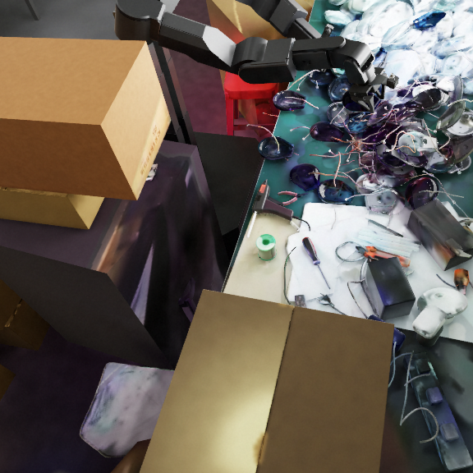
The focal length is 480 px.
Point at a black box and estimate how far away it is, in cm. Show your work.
Location: (401, 297)
Opposite edges: (379, 259), (400, 316)
Apparent size = √((400 - 379)² + (316 - 259)²) = 61 px
Physical size ≈ 15.7 cm
Distance = focal length · physical size / apparent size = 480 · 15.7 / 61 = 123.5 cm
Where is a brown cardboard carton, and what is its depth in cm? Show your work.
Location: (5, 137)
Opposite edges: (50, 191), (55, 38)
Apparent size = √((55 - 50)² + (191 - 38)²) = 153 px
Physical size ≈ 39.3 cm
Distance = focal length · physical size / apparent size = 480 · 39.3 / 153 = 123.3 cm
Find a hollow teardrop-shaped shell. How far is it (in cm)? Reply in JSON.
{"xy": [273, 145], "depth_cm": 165.4}
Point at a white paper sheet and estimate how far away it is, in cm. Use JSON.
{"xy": [342, 230], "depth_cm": 143.5}
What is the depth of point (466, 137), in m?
1.489
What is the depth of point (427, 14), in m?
1.812
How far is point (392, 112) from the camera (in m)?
1.586
